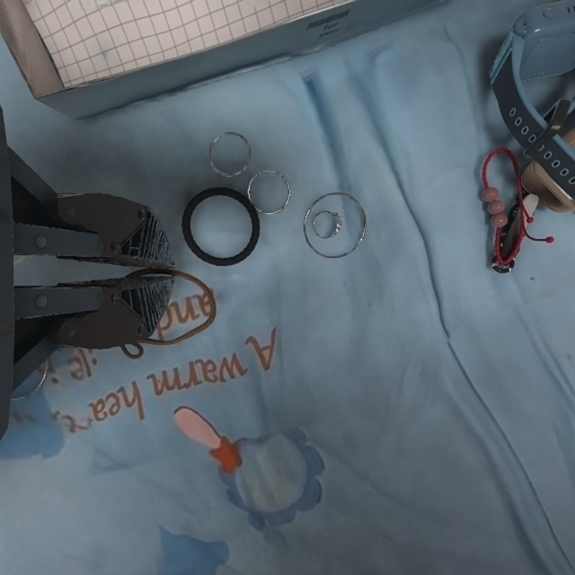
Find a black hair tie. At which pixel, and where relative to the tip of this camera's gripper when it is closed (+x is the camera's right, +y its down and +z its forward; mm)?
(187, 225), offset (4, -34, 28)

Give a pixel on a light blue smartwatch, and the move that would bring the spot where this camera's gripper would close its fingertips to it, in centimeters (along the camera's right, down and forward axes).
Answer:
(549, 29), offset (20.6, -12.1, -3.6)

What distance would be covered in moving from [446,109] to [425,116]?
14mm

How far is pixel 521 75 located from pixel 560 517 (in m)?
0.268

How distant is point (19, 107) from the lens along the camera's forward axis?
8.96 inches

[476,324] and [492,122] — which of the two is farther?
[476,324]

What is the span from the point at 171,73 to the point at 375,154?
0.448 ft

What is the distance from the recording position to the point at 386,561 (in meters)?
0.208

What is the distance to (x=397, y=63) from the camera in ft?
0.705

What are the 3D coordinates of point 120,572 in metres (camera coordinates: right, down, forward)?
(-0.115, 0.197, 0.223)

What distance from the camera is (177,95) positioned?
0.228 meters

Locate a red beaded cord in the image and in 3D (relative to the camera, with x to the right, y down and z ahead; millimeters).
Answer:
[490, 195], at (128, -58, 203)

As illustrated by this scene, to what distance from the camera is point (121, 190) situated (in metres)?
0.231

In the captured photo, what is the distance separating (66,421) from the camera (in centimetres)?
22.6

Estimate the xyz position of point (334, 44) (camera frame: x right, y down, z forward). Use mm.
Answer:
(32, -165, 218)

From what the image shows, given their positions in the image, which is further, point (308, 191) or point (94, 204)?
point (308, 191)

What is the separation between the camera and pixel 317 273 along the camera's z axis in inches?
9.19

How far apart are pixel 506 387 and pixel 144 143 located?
29.8 cm

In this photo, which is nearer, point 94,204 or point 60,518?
point 94,204

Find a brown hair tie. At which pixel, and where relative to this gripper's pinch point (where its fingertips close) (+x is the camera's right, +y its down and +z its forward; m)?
(140, 273), offset (-0.015, 0.001, -0.004)

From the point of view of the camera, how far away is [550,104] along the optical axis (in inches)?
7.71
